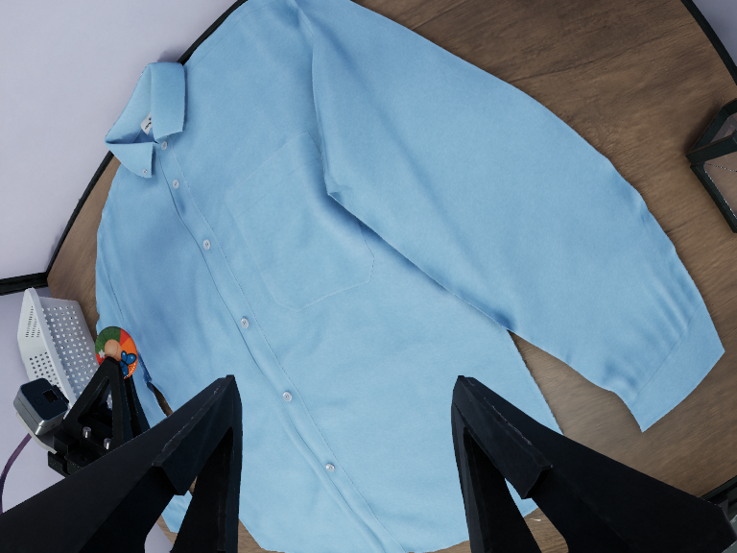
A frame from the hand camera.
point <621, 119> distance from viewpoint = 20.4 cm
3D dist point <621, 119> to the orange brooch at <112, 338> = 43.0 cm
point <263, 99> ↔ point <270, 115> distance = 2.3 cm
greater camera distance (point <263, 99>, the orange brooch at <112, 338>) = point <263, 99>
